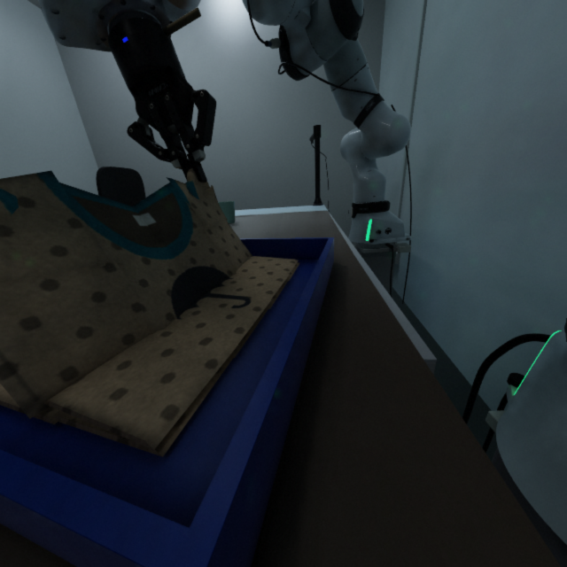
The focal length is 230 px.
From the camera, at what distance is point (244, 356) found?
0.539 feet

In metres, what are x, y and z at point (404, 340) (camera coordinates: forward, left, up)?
(0.176, -0.094, -0.044)

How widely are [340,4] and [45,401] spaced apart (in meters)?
0.782

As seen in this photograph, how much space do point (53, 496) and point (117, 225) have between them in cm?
19.3

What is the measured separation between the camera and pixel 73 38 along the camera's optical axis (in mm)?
265

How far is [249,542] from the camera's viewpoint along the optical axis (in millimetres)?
72

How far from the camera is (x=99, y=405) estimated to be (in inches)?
4.75

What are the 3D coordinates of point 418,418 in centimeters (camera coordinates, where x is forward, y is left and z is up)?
(11.7, -7.0, -7.0)

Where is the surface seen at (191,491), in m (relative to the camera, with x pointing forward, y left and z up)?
(0.091, 0.037, -0.084)

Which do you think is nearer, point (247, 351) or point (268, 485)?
point (268, 485)

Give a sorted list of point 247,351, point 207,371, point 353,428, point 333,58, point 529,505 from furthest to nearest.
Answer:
point 333,58 > point 529,505 > point 247,351 > point 207,371 > point 353,428

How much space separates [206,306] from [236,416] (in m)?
0.123

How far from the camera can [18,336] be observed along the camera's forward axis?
0.125 m

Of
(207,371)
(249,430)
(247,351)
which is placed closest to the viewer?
(249,430)

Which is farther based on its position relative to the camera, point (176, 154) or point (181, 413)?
point (176, 154)

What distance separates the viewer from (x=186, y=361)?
0.490 feet

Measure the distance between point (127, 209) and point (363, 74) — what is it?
748mm

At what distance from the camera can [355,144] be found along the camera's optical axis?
0.764 m

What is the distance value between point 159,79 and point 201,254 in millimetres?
235

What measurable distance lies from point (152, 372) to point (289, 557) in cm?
11.2

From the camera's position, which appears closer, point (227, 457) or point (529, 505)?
point (227, 457)

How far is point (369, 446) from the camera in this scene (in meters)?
0.107

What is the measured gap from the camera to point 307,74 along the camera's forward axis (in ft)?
2.067
